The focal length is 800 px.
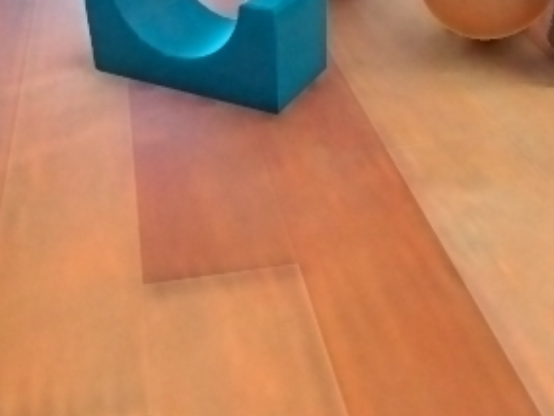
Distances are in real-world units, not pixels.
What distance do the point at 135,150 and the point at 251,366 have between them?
0.248 feet

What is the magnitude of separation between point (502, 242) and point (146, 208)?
0.245 feet

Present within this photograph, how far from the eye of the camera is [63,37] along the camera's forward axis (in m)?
0.248

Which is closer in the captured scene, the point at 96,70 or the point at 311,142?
the point at 311,142

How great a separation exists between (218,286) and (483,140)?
7.9 cm

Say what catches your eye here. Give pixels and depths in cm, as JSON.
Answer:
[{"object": "blue arch", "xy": [277, 20], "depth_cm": 18.9}]

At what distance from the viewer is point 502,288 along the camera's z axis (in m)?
0.152

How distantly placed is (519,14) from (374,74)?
43 millimetres

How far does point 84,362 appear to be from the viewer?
0.139 m

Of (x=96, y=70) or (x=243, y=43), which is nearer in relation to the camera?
(x=243, y=43)

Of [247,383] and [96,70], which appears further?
[96,70]

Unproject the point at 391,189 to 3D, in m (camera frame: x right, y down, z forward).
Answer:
(0.025, -0.004, 0.178)

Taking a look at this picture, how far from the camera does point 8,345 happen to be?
142 mm

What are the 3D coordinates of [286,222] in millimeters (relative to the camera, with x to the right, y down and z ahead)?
(2, 3, 169)

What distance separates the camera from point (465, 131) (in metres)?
0.198

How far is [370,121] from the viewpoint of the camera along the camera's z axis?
203 mm

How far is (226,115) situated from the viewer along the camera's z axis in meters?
0.206

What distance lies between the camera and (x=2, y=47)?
0.244m
